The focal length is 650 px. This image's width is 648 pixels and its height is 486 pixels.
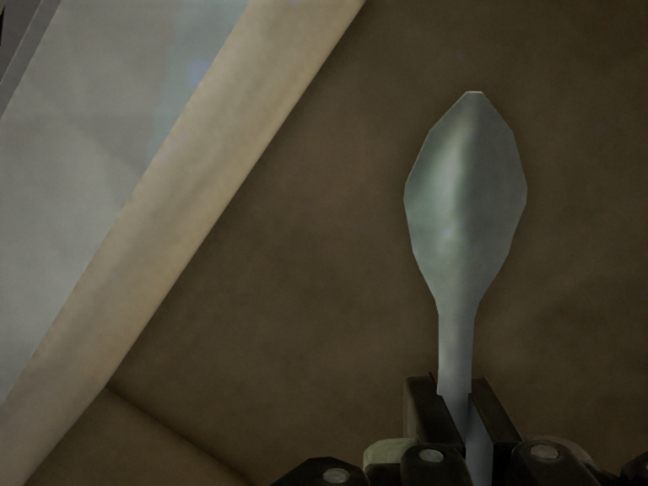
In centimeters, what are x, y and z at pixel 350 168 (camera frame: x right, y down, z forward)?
(0.7, -2.0, 17.5)

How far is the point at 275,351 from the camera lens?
0.636 feet

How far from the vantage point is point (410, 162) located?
172 millimetres

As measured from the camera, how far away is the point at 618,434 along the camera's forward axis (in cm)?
19.0

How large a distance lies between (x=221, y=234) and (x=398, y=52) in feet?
0.23

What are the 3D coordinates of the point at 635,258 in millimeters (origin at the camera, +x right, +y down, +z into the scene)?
(84, 4, 174)

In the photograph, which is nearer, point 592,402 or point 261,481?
point 592,402

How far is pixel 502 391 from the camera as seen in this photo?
190 millimetres

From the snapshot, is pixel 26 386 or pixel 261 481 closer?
pixel 26 386

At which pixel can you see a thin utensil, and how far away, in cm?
(483, 174), 13.3 cm

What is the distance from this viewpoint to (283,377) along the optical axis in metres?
0.20

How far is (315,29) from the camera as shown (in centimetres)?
10.4

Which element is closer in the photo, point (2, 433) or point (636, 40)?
point (2, 433)

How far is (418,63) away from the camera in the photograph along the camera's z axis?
165 millimetres

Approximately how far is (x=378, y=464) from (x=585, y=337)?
0.09 meters

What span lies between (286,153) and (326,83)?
2.1cm

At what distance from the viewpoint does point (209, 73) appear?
5.5 centimetres

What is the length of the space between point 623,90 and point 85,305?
0.14 metres
